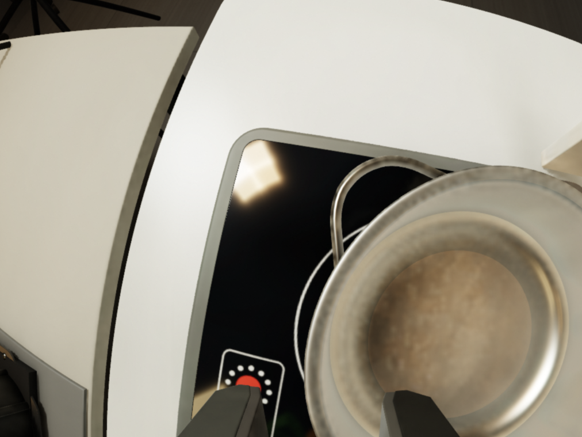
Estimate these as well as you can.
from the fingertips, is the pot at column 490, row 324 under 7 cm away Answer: no
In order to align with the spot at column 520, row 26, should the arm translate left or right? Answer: right
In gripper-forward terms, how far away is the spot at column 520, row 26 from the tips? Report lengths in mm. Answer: 135 mm
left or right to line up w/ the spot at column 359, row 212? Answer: right
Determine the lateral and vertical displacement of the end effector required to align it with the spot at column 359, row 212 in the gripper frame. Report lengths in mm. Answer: right by 13 mm and up by 39 mm
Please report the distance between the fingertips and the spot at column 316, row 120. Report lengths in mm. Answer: 130 mm
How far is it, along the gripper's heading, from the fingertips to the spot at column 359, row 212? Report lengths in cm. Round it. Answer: 8 cm
